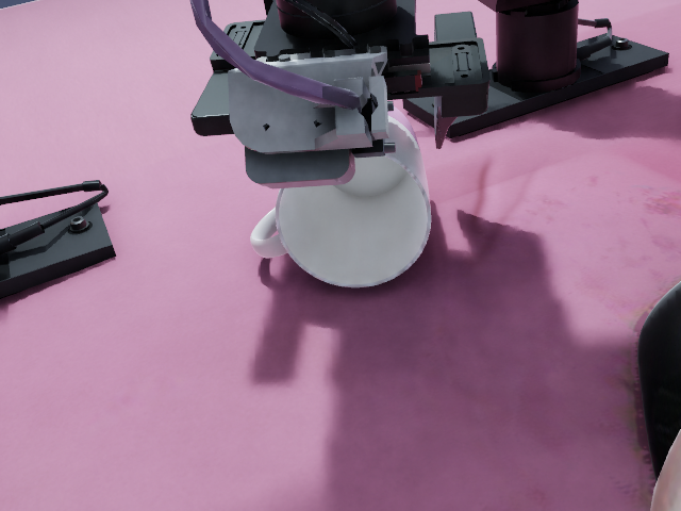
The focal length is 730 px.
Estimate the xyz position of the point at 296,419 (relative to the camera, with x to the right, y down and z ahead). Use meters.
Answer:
(-0.020, 0.075, 0.330)

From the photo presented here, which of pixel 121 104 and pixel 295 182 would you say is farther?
pixel 121 104

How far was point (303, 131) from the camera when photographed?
28.0cm

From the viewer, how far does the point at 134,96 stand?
28.50 inches

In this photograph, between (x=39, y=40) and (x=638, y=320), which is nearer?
(x=638, y=320)

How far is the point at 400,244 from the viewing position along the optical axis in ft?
1.348

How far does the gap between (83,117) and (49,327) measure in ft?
1.086

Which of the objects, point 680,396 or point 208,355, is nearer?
point 680,396

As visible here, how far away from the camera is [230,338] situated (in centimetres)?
38.0

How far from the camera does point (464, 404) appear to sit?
12.58 inches

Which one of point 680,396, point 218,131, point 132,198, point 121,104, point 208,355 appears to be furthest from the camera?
point 121,104

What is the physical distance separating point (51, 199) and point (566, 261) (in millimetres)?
388

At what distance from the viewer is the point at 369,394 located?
0.334 metres

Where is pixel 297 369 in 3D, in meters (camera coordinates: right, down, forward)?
(-0.021, 0.056, 0.354)

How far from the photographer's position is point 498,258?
405 millimetres

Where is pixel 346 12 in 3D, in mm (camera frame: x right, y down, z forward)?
(3, -108, 324)

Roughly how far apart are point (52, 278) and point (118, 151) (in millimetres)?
185

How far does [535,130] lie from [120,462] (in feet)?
1.224

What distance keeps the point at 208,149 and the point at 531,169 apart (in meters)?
0.260

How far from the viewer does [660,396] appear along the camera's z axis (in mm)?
286

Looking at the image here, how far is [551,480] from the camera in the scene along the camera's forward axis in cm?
28.1

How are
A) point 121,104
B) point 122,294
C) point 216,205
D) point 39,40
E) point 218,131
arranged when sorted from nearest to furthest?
point 218,131
point 122,294
point 216,205
point 121,104
point 39,40

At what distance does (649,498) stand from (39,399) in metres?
0.289
